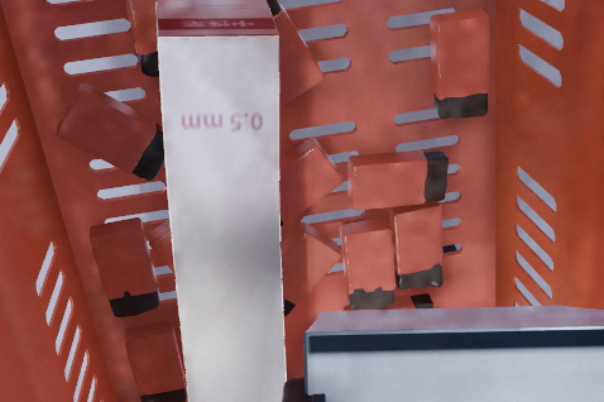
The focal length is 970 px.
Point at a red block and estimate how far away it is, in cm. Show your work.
Location: (421, 240)
Opposite edges: (393, 246), (442, 244)
Size in pixels = √((442 − 393)² + (246 − 244)²) = 49 px
True size ≈ 2.3 cm
Distance from the camera = focal length × true size ÷ size in pixels = 970 × 2.3 ÷ 49 = 45.5 cm
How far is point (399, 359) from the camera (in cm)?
15.0
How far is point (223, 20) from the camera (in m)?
0.343
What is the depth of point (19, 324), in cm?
34.7
